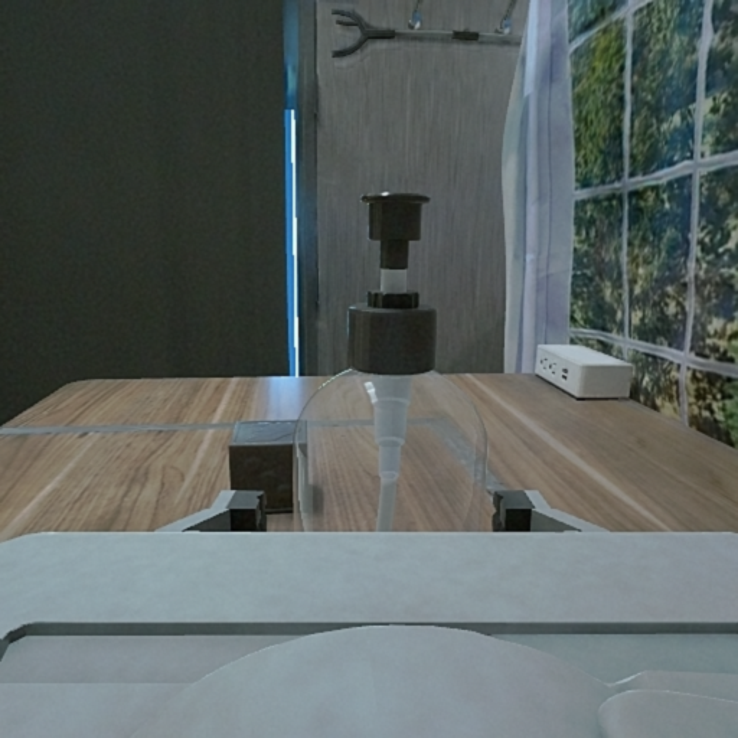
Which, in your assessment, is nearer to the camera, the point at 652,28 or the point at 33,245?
the point at 652,28

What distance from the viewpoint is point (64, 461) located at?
1.636 ft

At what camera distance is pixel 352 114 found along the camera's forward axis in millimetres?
1879

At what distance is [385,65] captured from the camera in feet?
6.097

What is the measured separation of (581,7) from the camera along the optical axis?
2.595ft

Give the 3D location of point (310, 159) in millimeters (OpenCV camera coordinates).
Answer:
(-195, -700, 1882)

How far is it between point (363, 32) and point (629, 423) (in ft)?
5.389

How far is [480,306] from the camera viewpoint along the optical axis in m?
2.085

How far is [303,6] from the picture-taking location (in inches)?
69.97

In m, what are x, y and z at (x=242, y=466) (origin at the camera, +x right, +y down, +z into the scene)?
(-0.089, 0.069, 0.398)

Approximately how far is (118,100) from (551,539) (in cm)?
199.6

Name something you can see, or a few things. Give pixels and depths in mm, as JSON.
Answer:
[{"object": "dispenser bottle", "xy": [412, 447], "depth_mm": 169}, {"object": "white power outlet box", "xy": [580, 381], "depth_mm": 707}]

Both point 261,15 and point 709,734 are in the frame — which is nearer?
point 709,734

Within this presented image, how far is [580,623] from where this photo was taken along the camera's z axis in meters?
0.109

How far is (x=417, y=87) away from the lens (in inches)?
74.26

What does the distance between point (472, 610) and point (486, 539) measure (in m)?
0.028

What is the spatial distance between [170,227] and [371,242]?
0.668 m

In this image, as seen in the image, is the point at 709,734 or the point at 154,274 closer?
the point at 709,734
